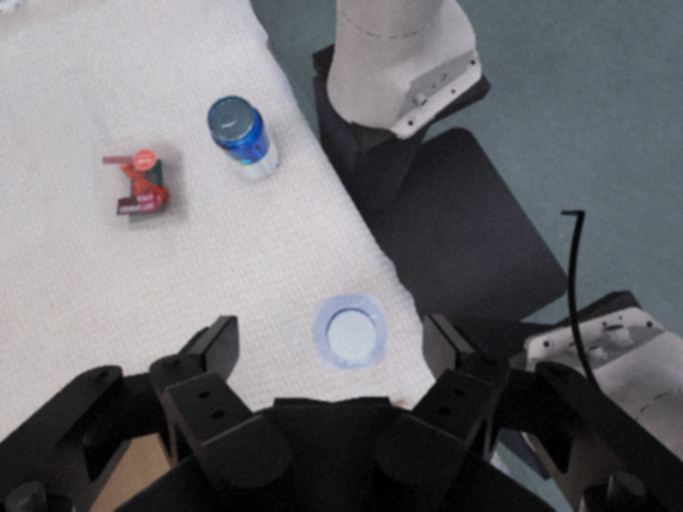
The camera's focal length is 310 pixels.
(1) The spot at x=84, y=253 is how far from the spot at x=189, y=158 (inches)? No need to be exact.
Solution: Somewhere around 8 in.
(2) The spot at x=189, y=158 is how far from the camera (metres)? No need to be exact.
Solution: 0.46 m or so.
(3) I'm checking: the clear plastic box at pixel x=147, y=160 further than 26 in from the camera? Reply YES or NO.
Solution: NO
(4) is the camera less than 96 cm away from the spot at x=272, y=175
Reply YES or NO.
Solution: YES
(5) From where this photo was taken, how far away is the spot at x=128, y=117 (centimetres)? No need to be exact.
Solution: About 47 cm from the camera.
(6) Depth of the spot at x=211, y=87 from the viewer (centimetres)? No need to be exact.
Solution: 48 cm from the camera.
